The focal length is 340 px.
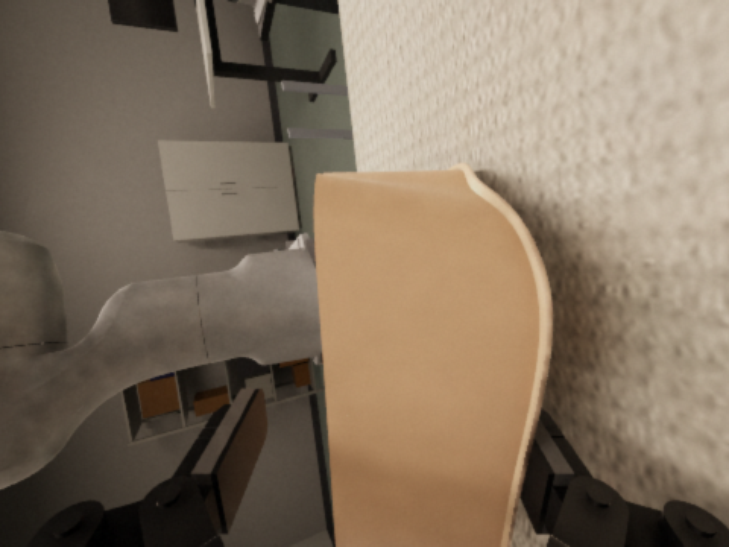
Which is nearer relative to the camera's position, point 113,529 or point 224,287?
point 113,529

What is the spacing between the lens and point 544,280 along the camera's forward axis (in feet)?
0.26

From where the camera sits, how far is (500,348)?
0.09m

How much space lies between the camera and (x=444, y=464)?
0.10 metres

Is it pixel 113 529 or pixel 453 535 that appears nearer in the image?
pixel 113 529

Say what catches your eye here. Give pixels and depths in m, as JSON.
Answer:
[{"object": "light brown box", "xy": [391, 301], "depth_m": 0.088}]

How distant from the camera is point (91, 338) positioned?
0.34 metres

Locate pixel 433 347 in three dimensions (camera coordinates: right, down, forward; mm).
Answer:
(19, 20, 90)

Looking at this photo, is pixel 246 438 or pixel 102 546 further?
pixel 246 438

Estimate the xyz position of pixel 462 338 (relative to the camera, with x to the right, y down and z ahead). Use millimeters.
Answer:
(26, 17, 88)

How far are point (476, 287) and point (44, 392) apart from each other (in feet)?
1.37

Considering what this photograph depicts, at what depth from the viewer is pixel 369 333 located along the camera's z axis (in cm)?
9.2

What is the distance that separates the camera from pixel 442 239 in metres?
0.09

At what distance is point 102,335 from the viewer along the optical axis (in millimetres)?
346

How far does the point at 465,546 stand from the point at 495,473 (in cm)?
3.6

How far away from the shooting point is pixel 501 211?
0.10 metres

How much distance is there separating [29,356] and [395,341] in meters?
0.41

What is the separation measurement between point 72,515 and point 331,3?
62.9cm
